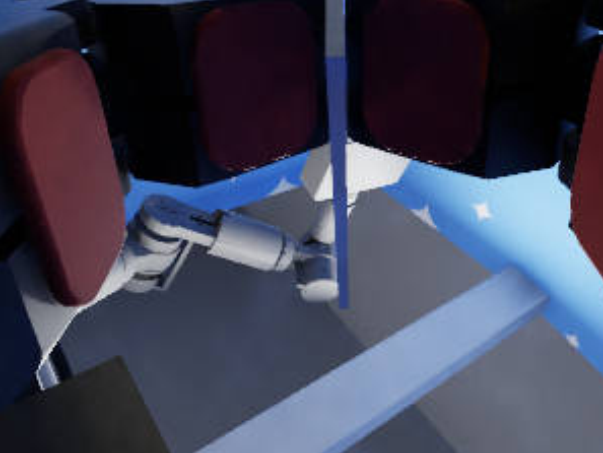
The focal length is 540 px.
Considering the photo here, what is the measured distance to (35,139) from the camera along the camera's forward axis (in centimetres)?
6.7

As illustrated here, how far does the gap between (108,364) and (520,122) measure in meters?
0.302

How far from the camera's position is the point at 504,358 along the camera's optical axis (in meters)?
1.661

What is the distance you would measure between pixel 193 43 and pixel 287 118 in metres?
0.028

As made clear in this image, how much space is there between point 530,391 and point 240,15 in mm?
1747

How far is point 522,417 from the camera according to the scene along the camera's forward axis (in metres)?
1.687

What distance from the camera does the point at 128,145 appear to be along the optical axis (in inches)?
4.74

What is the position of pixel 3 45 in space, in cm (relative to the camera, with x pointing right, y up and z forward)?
(-3.6, 2.2, 6.8)

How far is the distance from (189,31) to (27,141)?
49 mm

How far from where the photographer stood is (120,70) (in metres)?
0.111

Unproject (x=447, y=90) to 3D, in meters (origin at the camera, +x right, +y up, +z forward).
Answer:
(0.030, 0.028, 0.108)

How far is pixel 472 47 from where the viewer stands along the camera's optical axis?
0.331 feet

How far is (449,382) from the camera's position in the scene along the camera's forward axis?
1.957 m

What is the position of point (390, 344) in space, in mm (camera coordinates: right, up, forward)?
(146, -185, 867)

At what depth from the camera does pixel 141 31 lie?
10.5 cm

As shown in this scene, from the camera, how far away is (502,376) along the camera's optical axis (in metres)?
1.700

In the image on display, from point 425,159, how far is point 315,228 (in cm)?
78.3
